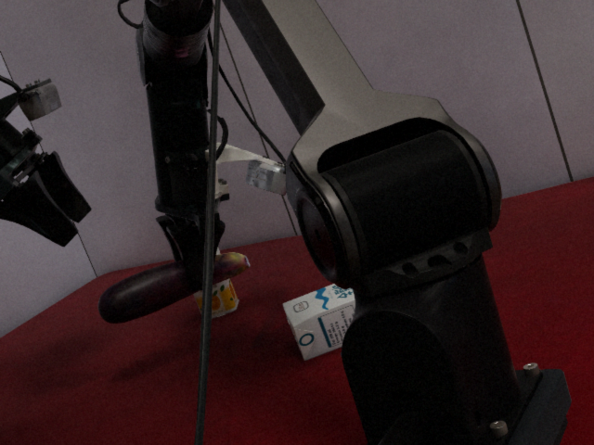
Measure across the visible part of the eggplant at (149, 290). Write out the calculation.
Actual size ≈ 9.3 cm
Opposite edges: (99, 311), (186, 276)
Size in the image = √((186 − 99)² + (311 − 276)²) = 94 px
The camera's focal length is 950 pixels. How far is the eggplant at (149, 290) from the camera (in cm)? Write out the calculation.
Distance from the camera = focal length × actual size / size in the image = 950 × 9.3 / 94 = 94.0 cm
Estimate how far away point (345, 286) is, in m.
0.490
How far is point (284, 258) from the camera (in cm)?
126.7
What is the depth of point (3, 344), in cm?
135.8
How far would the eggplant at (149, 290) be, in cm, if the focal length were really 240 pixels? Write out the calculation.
Distance from the camera = focal length × actual size / size in the image = 240 × 9.3 / 94 = 23.7 cm
